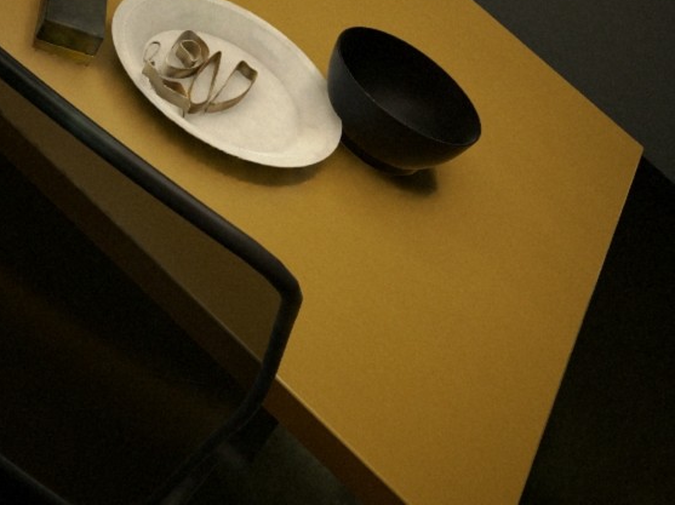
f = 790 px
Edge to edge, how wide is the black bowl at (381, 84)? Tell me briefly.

Around 15.5 centimeters, I'd say.

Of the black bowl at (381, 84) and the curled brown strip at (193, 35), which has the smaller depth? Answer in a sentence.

Pretty sure it's the curled brown strip.

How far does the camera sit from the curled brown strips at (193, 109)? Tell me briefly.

Looks like 67.5 centimeters.

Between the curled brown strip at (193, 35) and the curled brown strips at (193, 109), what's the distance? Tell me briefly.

Somewhere around 10.7 centimeters.

